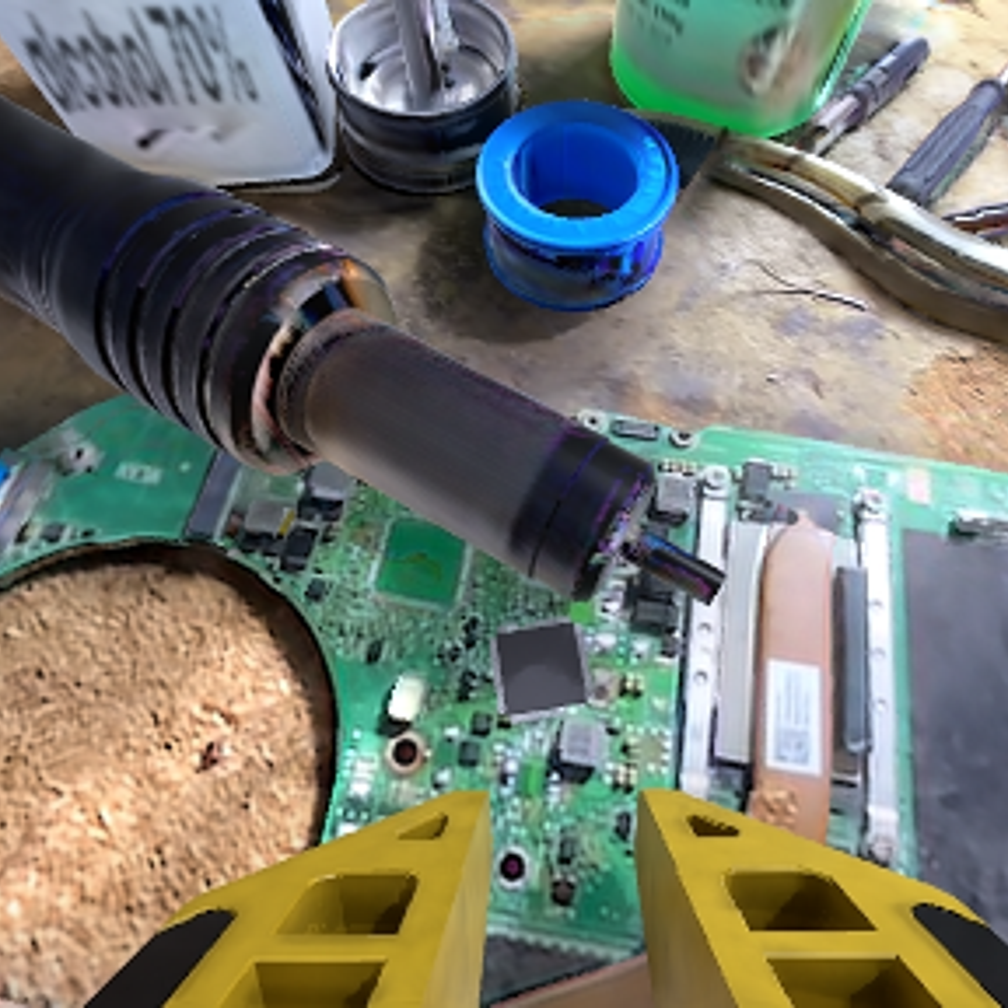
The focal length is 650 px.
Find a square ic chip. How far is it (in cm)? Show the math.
Position in the image: (551, 680)
Endpoints: (494, 678), (587, 661)
Size in the image = sqrt((587 - 494)**2 + (678 - 661)**2) = 95 px
Actual size ~ 1.5 cm
Distance = focal length * actual size / size in the image = 650 * 1.5 / 95 = 10.3 cm
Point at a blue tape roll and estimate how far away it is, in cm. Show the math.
Position in the image: (586, 162)
Endpoints: (577, 102), (577, 311)
Size in the image = 311 - 102 = 209 px
Actual size ~ 4.3 cm
Distance = focal length * actual size / size in the image = 650 * 4.3 / 209 = 13.4 cm
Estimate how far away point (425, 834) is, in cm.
7.8
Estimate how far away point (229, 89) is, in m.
0.129
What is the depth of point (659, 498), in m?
0.118
